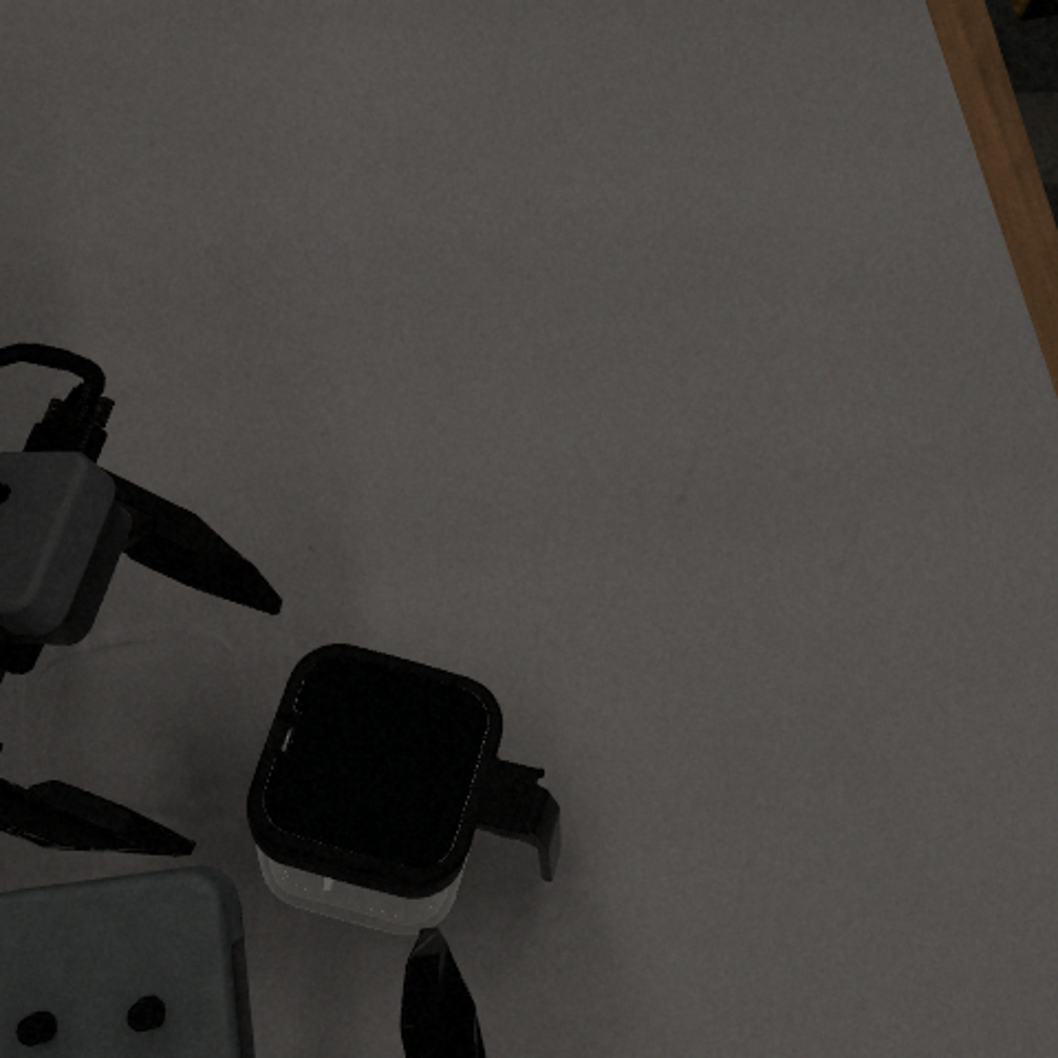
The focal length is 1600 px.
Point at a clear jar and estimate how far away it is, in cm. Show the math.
Location: (353, 785)
Endpoints: (260, 757), (561, 843)
Span in the image = √((561 − 260)² + (843 − 757)²) = 313 px
Actual span ≈ 10.7 cm
Depth = focal length × actual span / span in the image = 1600 × 10.7 / 313 = 54.7 cm
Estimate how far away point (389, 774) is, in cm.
52.5
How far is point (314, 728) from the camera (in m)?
0.528
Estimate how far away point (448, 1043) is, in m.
0.363
